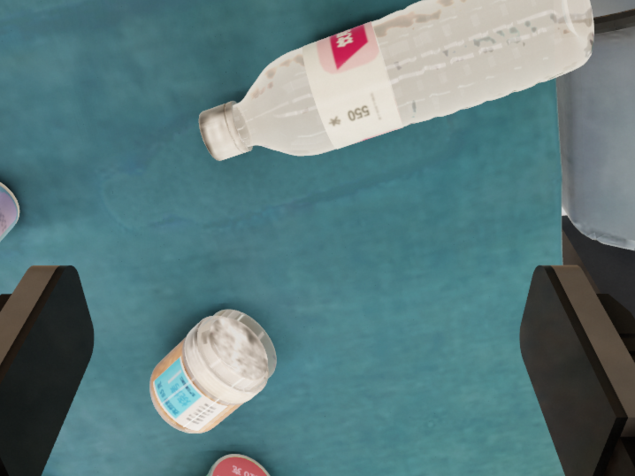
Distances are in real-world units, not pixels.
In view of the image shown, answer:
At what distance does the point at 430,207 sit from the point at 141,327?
254 millimetres

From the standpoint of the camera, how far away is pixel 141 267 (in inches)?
18.90

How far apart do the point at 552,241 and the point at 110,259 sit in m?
0.333

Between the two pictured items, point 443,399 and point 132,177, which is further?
point 443,399

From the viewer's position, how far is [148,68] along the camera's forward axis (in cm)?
39.6

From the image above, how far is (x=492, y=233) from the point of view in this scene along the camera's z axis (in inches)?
18.12

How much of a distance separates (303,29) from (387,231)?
157 millimetres

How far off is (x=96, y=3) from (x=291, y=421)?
38.3cm

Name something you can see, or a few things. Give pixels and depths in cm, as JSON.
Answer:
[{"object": "clear water bottle", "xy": [414, 42], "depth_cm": 32.9}, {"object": "jar", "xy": [185, 414], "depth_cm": 46.7}]

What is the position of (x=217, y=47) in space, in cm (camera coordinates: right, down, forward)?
(-6.2, -11.8, 38.8)

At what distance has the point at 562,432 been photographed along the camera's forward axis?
4.03 inches

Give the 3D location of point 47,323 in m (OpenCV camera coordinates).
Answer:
(-0.045, 0.014, 0.104)

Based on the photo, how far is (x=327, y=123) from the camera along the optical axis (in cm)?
34.7

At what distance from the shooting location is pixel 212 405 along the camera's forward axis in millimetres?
462

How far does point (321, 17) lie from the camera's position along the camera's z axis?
14.88 inches

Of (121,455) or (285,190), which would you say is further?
(121,455)

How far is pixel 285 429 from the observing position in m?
0.580

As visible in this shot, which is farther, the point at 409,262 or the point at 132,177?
the point at 409,262
